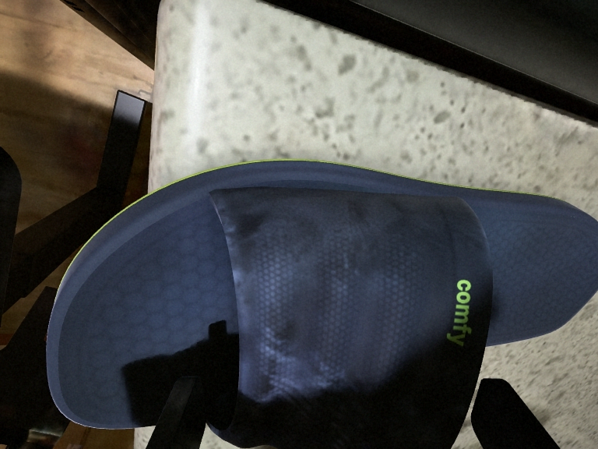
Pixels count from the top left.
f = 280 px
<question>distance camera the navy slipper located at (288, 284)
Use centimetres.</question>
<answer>Approx. 8.1 cm</answer>
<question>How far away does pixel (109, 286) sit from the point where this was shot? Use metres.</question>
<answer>Approx. 0.089 m</answer>
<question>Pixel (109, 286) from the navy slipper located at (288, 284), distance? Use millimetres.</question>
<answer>Approx. 58 mm</answer>
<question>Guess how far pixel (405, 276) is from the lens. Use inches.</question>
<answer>Approx. 3.2 in</answer>
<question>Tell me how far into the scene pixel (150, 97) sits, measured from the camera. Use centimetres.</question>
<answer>Approx. 82.6 cm</answer>
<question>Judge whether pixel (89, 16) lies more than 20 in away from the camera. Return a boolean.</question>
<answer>False</answer>
